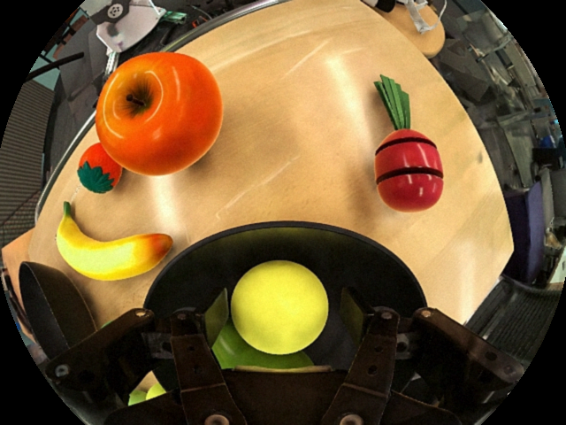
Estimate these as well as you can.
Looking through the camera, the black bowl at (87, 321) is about 12.1 cm away.
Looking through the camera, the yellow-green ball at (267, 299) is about 8.9 cm away.
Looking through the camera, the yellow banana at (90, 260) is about 10.8 cm away.
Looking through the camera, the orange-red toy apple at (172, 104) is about 6.8 cm away.
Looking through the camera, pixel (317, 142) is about 14.6 cm away.
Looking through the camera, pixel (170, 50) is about 17.2 cm away.
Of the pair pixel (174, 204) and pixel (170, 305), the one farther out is pixel (174, 204).
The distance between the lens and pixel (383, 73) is 14.7 cm.
